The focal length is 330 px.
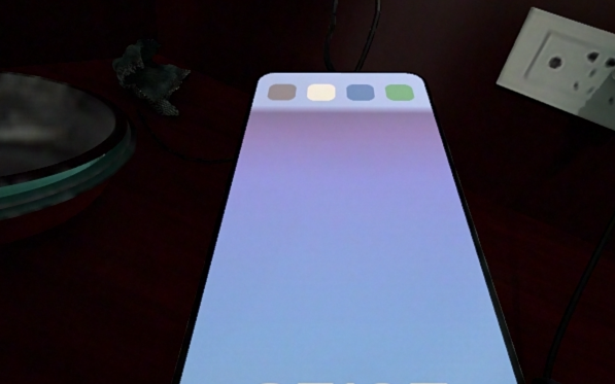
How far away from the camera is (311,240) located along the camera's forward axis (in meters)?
0.091

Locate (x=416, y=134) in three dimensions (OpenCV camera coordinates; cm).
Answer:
(4.1, -2.1, 11.9)

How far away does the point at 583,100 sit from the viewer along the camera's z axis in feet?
1.047

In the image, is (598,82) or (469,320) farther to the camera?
(598,82)

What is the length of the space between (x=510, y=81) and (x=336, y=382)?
383 mm

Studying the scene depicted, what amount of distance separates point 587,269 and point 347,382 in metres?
0.224

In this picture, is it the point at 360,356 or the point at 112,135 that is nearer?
the point at 360,356

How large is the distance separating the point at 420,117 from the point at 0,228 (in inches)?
9.07

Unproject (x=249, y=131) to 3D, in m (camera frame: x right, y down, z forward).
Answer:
(-0.020, -0.022, 0.125)

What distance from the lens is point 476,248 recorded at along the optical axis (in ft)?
0.282

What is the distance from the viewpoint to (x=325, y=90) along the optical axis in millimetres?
141

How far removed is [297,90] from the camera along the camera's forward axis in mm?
142

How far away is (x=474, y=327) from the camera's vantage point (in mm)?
72

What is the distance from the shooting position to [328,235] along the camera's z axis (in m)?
0.092

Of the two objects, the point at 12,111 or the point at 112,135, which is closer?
the point at 112,135

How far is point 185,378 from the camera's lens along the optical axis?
0.070 metres
